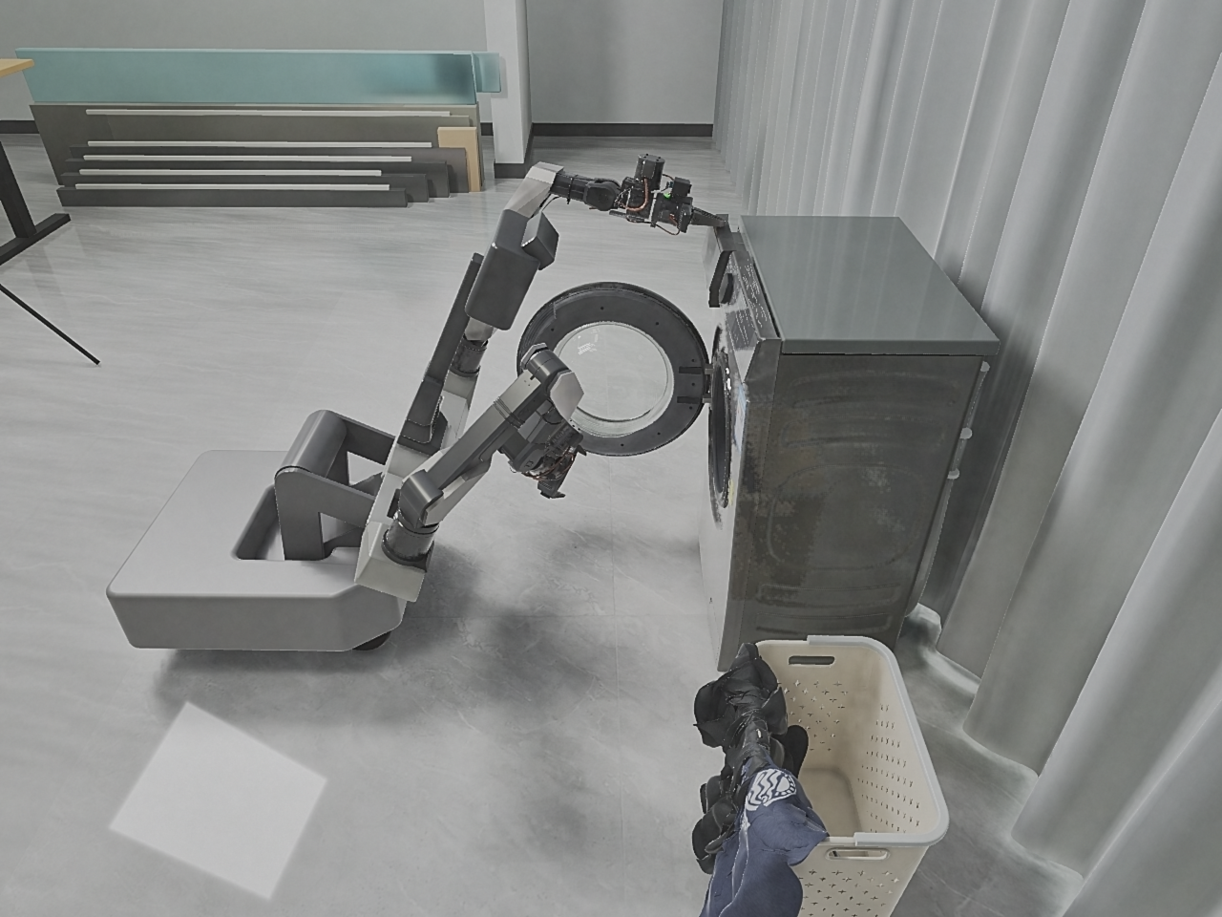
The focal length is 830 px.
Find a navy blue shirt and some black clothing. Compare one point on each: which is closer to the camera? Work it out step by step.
Navy blue shirt: at (775, 798), depth ≈ 122.5 cm
Black clothing: at (718, 808), depth ≈ 141.8 cm
Depths: 122.5 < 141.8
Closer to the camera: navy blue shirt
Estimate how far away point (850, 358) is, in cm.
138.3
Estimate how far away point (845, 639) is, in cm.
147.5
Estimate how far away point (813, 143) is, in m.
2.882
